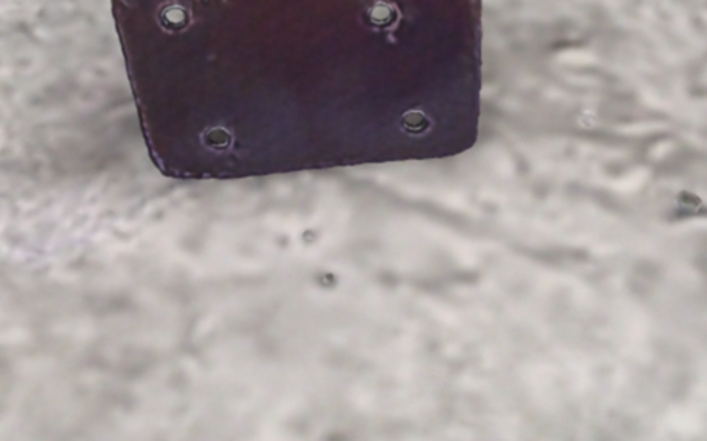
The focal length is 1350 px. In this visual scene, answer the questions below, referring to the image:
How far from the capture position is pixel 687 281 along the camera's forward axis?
769 millimetres

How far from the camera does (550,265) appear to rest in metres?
0.780

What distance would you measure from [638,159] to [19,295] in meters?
0.378

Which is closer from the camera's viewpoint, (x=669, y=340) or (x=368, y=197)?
(x=669, y=340)

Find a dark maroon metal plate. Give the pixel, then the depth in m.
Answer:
(291, 60), 0.781 m

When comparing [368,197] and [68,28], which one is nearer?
[368,197]

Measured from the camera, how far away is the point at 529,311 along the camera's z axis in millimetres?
764

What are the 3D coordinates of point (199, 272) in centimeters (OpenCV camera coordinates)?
(-9.1, 3.1, 79.2)

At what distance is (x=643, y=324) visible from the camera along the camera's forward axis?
29.72 inches

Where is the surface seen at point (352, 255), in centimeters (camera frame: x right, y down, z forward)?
(0.0, 2.1, 79.2)

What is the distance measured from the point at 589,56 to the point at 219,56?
0.245m

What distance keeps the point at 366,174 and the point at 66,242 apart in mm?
185

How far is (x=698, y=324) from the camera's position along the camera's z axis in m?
0.753

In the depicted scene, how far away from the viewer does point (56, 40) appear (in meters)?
0.902

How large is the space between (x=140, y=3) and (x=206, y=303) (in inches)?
6.87

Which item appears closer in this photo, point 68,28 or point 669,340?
point 669,340

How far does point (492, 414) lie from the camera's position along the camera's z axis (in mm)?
730

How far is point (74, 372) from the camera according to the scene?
2.491 ft
